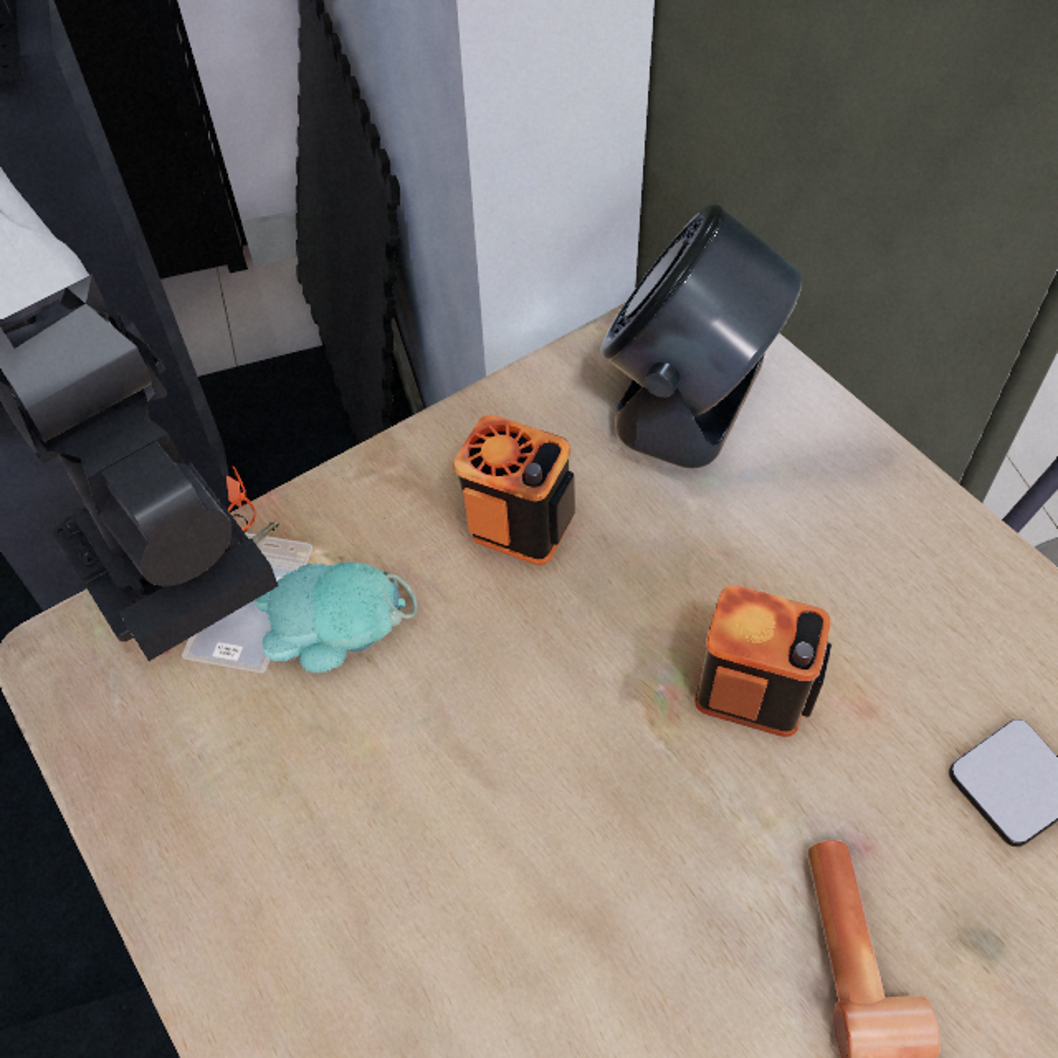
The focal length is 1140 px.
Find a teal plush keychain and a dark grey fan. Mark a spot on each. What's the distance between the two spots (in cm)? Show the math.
Teal plush keychain: pixel (341, 607), depth ≈ 82.9 cm
Dark grey fan: pixel (688, 364), depth ≈ 85.1 cm
Offset across the image ≈ 31.2 cm
Depth offset = 85.1 - 82.9 = 2.2 cm
Straight-line distance = sqrt(offset across the image^2 + depth offset^2) = sqrt(31.2^2 + 2.2^2) = 31.3 cm
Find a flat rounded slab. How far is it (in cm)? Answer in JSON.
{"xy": [996, 782], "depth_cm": 77.3}
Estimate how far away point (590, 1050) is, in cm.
69.0
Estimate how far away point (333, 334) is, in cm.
198.5
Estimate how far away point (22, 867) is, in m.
1.541
